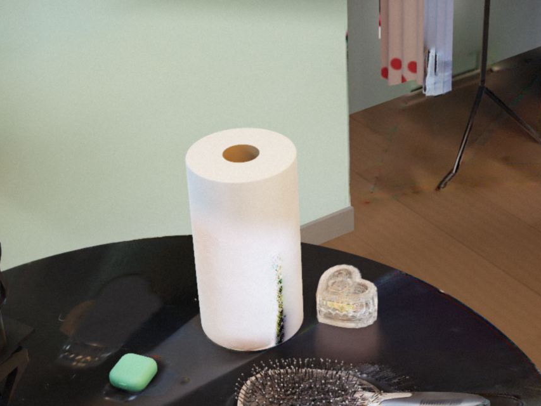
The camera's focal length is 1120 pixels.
<question>How far away from the viewer does the mint green earbud case at (144, 368) sit?
(A) 4.2 feet (B) 8.3 feet</question>
<answer>A</answer>
<question>Given 2 feet, is the glass heart box at (328, 314) nearer the camera than that?
(A) Yes (B) No</question>
<answer>B</answer>
<question>the depth at the paper towel roll at (254, 235)?
(A) 2.8 feet (B) 4.1 feet</question>
<answer>B</answer>
<question>what is distance of the paddle hairbrush at (348, 388) to the camera
(A) 8.4 feet (B) 4.0 feet</question>
<answer>B</answer>
<question>If you measured straight from the mint green earbud case at (144, 368) to the paddle hairbrush at (348, 388) with a ruler, what would you get?
(A) 0.8 feet (B) 1.3 feet (C) 2.2 feet (D) 3.7 feet</question>
<answer>A</answer>
<question>What distance is there between the glass heart box at (328, 314) and the surface at (195, 224)?
(A) 0.2 feet (B) 0.7 feet (C) 0.4 feet (D) 1.3 feet</question>
<answer>B</answer>
<question>How far does the camera sit from the surface at (239, 187)?
(A) 2.2 feet (B) 7.2 feet (C) 4.0 feet</question>
<answer>C</answer>
<question>How far does the surface at (242, 210) sit from the paper towel roll at (254, 235)? Measure in feet.</question>
<answer>0.1 feet</answer>
